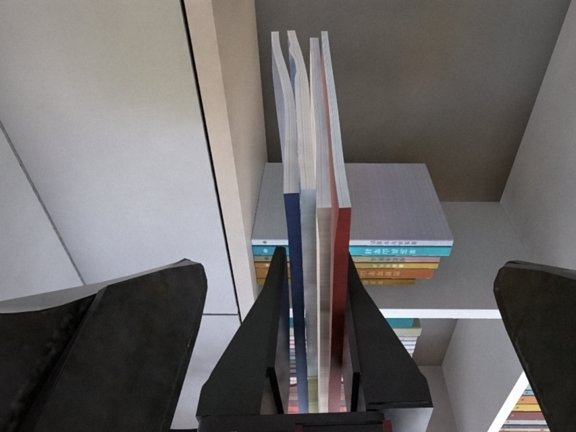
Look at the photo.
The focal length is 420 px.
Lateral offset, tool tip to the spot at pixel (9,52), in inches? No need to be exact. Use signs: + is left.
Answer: 9
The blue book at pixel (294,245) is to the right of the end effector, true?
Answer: no
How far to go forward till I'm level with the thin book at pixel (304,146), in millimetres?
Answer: 49
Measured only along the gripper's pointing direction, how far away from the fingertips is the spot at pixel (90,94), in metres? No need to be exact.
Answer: 0.23
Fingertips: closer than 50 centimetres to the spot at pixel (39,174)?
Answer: yes
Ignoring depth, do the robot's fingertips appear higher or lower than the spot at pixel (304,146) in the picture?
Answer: lower
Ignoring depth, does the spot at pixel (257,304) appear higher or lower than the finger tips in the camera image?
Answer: lower
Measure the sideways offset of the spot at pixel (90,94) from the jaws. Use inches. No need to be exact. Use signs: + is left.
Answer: 7
